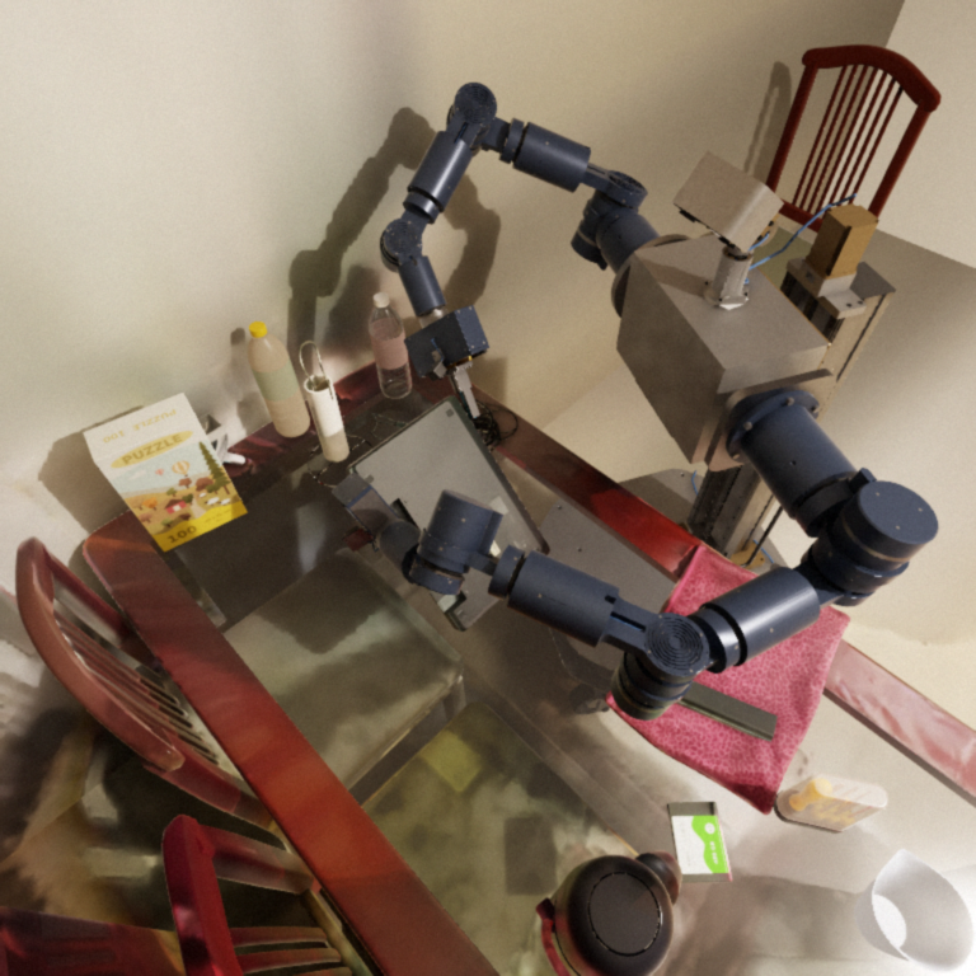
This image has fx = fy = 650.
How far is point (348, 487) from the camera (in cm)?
87.8
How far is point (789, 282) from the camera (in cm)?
107.5
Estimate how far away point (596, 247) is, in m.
1.281
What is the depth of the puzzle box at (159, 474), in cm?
103.5
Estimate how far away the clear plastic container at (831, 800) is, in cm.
81.4
